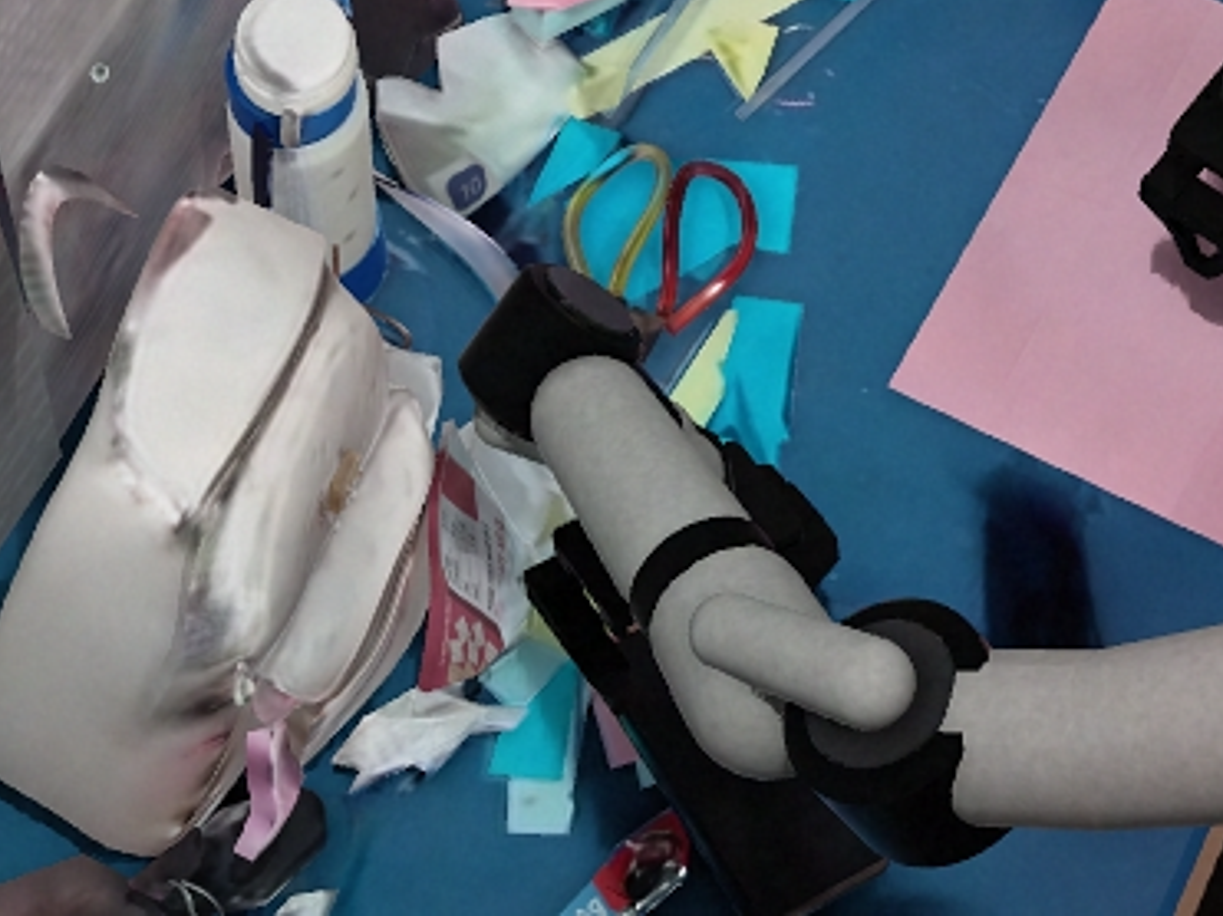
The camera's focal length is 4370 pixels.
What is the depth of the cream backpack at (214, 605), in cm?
209.5
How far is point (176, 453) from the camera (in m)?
1.93
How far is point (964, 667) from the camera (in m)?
1.67
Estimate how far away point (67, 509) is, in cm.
192.6
